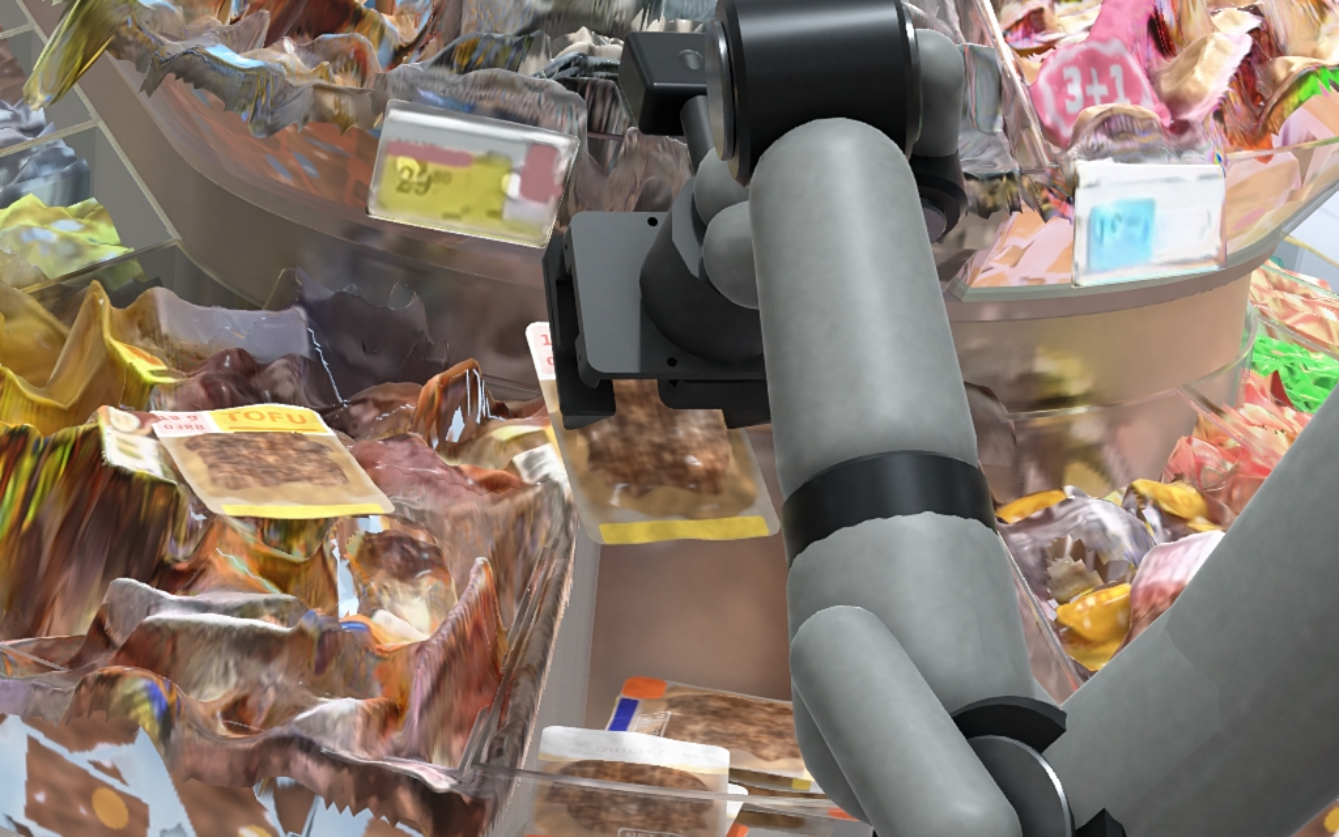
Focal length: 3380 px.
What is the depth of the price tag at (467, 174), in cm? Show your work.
Physical size ~ 8.2 cm
Endpoints: (375, 156), (563, 193)
Size in the image = sqrt((563 - 375)**2 + (193 - 156)**2) = 192 px
Depth = focal length * physical size / size in the image = 3380 * 8.2 / 192 = 144.4 cm
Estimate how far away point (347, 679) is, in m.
1.33
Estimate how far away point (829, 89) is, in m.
1.06
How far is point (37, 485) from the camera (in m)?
1.41
